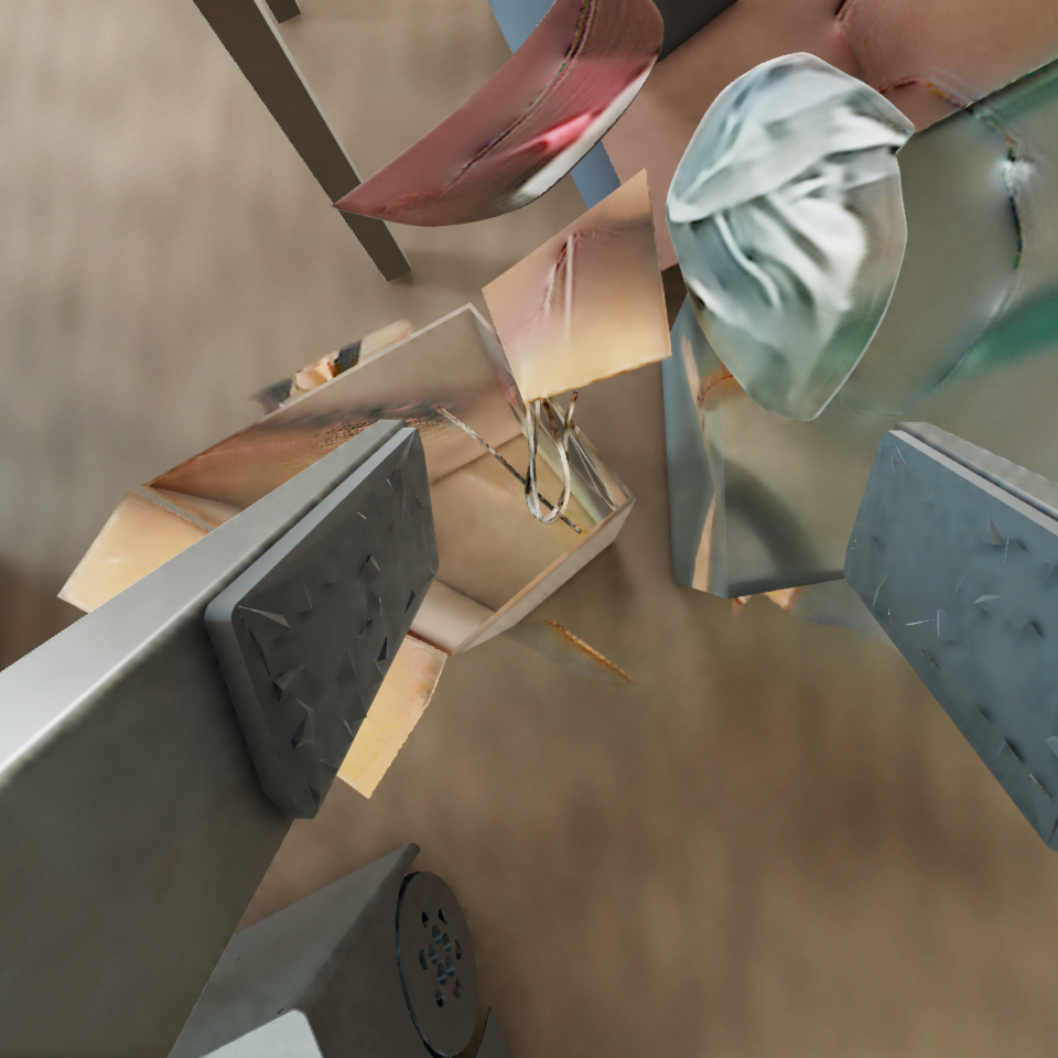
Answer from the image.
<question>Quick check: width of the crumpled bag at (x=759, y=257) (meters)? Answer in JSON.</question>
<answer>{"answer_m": 0.160}</answer>
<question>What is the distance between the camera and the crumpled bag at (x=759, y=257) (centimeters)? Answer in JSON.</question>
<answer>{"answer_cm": 31.7}</answer>
